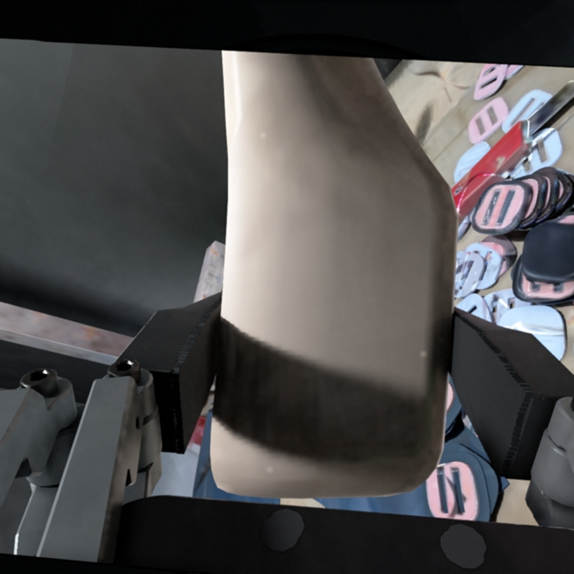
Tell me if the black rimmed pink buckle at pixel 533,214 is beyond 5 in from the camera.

Yes

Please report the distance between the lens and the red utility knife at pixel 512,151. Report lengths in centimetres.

34.8

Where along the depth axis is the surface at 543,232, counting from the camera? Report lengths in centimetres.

28.4

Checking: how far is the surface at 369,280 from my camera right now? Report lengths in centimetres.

10.4

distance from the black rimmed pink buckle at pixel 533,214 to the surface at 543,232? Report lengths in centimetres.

2.0

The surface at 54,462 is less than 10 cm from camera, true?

Yes

